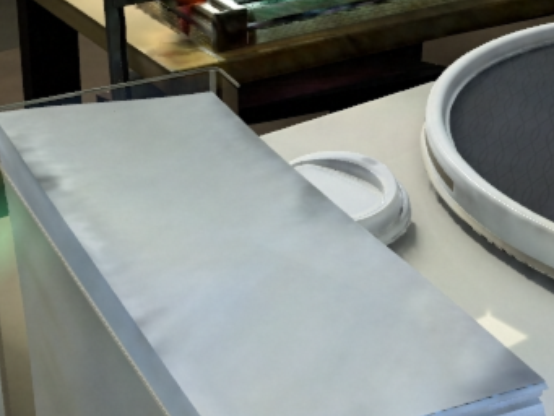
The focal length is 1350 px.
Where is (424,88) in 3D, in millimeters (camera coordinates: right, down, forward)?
(110, -88, 1000)

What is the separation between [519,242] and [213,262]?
0.389 m

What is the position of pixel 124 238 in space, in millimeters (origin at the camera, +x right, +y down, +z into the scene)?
(-47, 9, 413)

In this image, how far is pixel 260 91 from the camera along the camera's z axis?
4.420 ft

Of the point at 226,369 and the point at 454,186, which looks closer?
the point at 226,369

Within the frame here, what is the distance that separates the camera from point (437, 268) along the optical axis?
75.8 cm

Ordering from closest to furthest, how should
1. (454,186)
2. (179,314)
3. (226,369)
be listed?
1. (226,369)
2. (179,314)
3. (454,186)

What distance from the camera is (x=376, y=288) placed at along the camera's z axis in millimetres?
383

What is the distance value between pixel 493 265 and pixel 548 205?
0.181ft

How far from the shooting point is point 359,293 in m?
0.380

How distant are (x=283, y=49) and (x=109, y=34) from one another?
0.165 meters

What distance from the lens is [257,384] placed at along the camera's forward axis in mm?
343

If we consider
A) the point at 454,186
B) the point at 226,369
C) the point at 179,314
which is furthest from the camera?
the point at 454,186

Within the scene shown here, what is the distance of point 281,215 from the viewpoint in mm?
432

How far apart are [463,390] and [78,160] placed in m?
0.183

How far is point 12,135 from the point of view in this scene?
18.96 inches

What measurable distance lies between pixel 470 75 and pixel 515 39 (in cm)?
6.9

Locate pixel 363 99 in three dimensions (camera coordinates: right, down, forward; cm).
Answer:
(8.7, -10.9, 136.7)

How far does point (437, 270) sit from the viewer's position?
2.481 ft

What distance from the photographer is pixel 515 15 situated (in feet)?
4.744

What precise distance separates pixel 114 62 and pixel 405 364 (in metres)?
0.978

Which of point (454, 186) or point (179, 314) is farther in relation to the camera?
point (454, 186)
